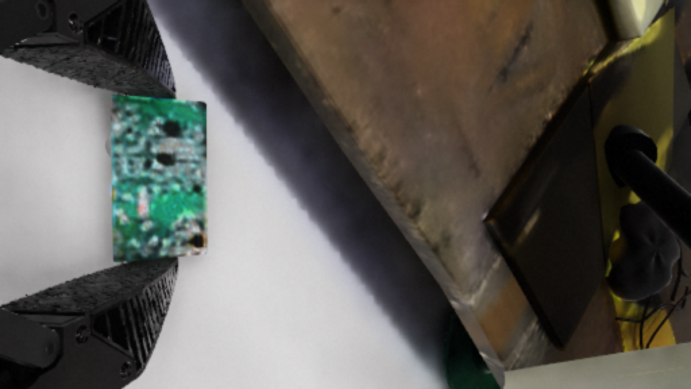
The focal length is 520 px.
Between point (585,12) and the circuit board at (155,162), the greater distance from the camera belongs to point (585,12).
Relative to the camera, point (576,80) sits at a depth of 229 mm.
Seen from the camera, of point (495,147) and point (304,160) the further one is point (304,160).
